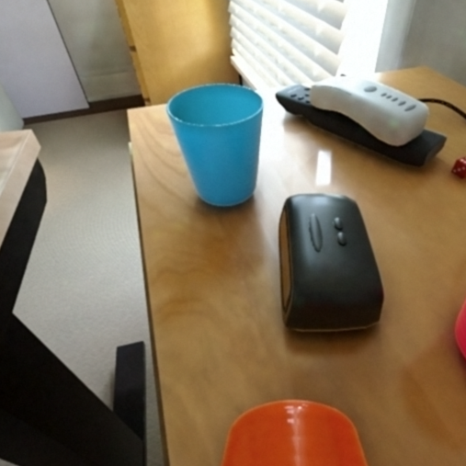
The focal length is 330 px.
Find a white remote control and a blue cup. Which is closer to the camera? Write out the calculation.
White remote control: at (346, 98), depth ≈ 33.9 cm
Blue cup: at (208, 129), depth ≈ 23.3 cm
Comparison: 23.3 < 33.9
Answer: blue cup
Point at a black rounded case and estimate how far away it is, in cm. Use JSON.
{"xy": [346, 273], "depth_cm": 19.8}
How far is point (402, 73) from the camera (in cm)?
53.3
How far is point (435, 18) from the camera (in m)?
0.555
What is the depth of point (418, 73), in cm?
53.0
